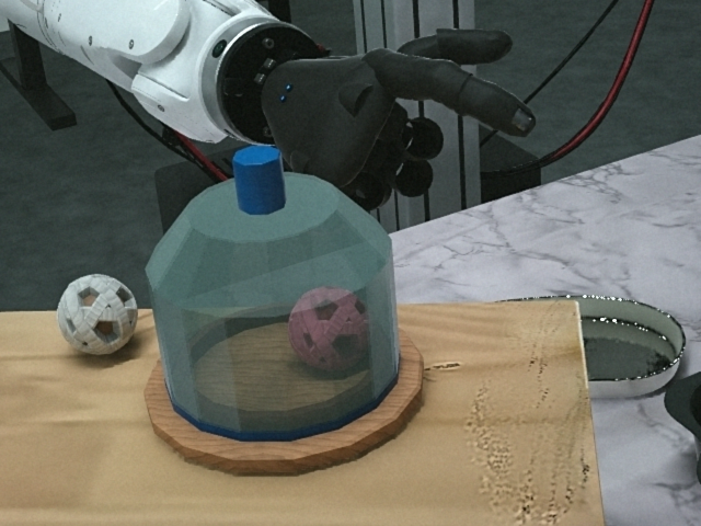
Q1. Estimate the distance from the camera to the cake board near <173, 432>.
a) 2847 millimetres
b) 269 millimetres
c) 1297 millimetres
d) 591 millimetres
A1. d) 591 millimetres

Q2. What's the distance from my viewpoint to the white ball near <92, 315>?
a) 1728 millimetres
b) 1060 millimetres
c) 650 millimetres
d) 2817 millimetres
A2. c) 650 millimetres

Q3. Given the point at <610, 446> and the point at <554, 487>, return the one farther from the camera.
a) the point at <610, 446>
b) the point at <554, 487>
A3. a) the point at <610, 446>

Q4. What distance separates the point at <336, 76> from the camera?
a) 441 millimetres
b) 1213 millimetres
c) 732 millimetres
A4. c) 732 millimetres

Q5. How far does the dome near <280, 328> lie from the point of view of this shot?
a) 549 millimetres
b) 2657 millimetres
c) 1208 millimetres
A5. a) 549 millimetres

Q6. Say how far the cake board near <173, 432> is from the dome near <280, 328>.
a) 136 millimetres
b) 84 millimetres
c) 221 millimetres
d) 360 millimetres
A6. b) 84 millimetres

